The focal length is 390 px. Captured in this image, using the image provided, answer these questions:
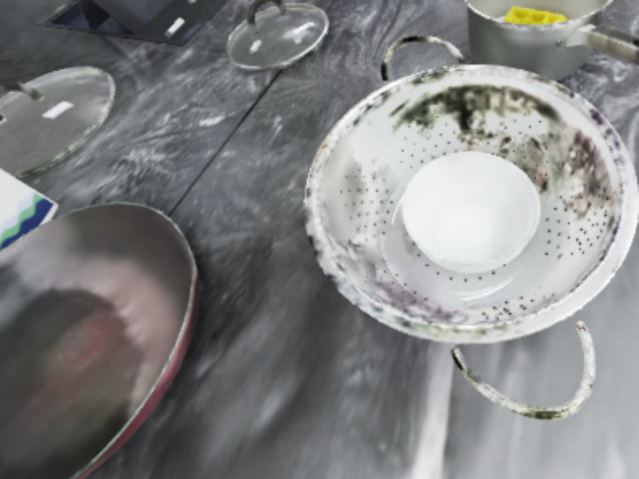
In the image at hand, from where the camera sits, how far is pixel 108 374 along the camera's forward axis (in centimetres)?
44.1

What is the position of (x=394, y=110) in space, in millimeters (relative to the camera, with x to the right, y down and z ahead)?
(76, -127, 351)

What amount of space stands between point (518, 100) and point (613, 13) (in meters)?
0.310

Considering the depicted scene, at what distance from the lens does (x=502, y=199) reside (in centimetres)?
34.2

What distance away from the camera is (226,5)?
2.356 ft

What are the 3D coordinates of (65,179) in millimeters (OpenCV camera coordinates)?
(-317, -94, 609)

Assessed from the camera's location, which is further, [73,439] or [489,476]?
[73,439]

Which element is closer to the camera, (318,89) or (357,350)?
(357,350)

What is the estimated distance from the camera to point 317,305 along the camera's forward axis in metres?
0.398

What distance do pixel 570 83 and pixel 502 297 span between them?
295 millimetres

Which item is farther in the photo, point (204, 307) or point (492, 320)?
point (204, 307)

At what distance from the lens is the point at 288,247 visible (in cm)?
43.8

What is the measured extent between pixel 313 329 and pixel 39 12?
0.959 meters

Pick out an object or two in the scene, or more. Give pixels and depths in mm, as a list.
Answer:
- frying pan [25, 431]: 446 mm
- white bowl [471, 212]: 359 mm
- round glass lid [63, 104]: 647 mm

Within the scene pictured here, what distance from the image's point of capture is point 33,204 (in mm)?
553

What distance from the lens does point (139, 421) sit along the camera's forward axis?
0.379 metres

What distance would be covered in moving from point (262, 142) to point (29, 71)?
0.531 metres

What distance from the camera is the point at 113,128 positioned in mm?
634
